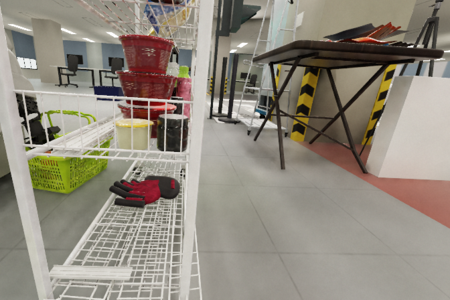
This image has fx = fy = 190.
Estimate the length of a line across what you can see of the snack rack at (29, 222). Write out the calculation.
True span ≈ 26.5 cm
Edge pixels: (4, 139), (202, 139)
Apparent span = 202 − 4 = 198 px
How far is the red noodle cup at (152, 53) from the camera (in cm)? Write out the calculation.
True span ≈ 9.4 cm
Edge pixels: (124, 51), (170, 55)
Apparent span = √((170 − 124)² + (55 − 51)²) = 46 px
Distance = focal length × true span / apparent span = 190 × 9.4 / 46 = 38.8 cm
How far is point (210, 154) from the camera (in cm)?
140.9
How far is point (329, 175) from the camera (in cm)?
118.6
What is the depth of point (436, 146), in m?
1.15
